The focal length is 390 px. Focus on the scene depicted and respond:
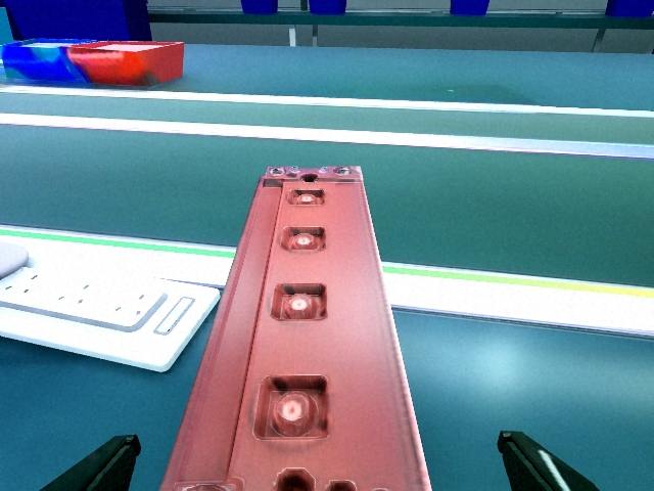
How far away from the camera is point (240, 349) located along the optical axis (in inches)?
4.19

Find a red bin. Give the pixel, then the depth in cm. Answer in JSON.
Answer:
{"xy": [95, 59], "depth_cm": 66.7}

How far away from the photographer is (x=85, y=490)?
72 millimetres

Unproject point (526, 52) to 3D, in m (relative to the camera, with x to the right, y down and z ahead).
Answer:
(0.553, -0.534, 1.068)

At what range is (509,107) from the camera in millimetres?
573

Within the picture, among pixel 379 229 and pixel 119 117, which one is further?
pixel 119 117

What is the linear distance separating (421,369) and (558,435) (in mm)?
57

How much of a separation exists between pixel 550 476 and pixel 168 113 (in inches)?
23.75

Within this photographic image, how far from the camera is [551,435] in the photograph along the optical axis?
0.153m

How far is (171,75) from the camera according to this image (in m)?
0.741

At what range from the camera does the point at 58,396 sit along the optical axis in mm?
168

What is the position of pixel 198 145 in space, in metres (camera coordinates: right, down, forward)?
(-0.147, -0.114, 0.441)

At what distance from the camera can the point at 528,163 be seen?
397 mm

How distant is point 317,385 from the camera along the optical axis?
97 millimetres

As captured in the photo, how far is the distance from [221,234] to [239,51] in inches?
38.61

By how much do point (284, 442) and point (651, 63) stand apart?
4.020 ft

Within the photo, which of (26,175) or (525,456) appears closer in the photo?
(525,456)

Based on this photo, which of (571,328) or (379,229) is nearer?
(571,328)
